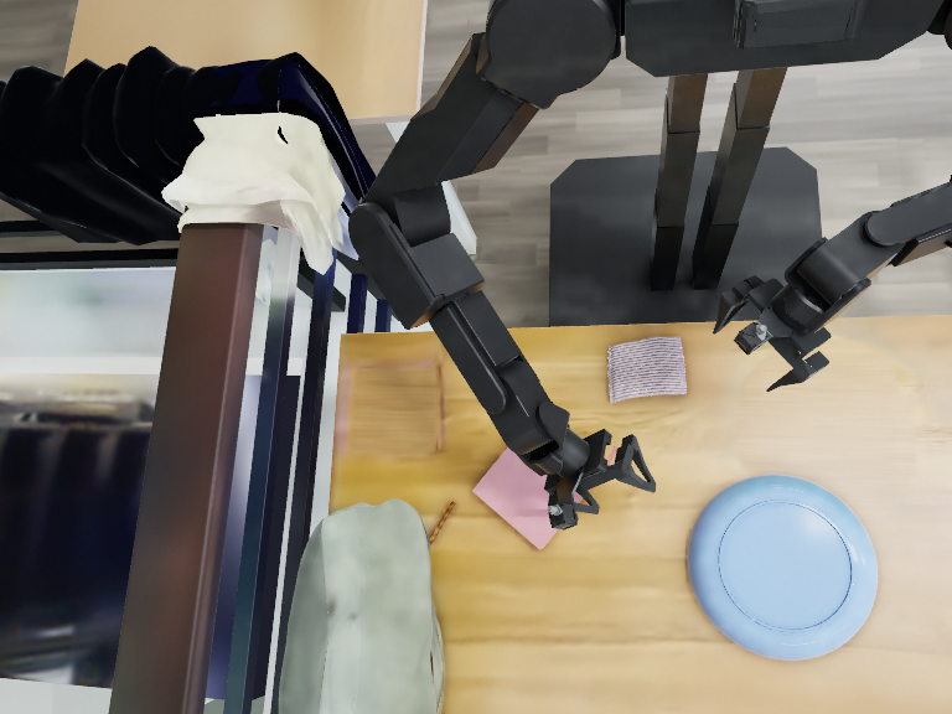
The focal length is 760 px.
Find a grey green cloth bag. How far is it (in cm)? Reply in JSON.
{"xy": [339, 652], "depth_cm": 98.5}
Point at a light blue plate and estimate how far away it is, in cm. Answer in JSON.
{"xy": [767, 541], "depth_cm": 105.1}
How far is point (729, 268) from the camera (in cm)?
170.3
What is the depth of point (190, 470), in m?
1.019
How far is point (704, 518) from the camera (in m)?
1.089
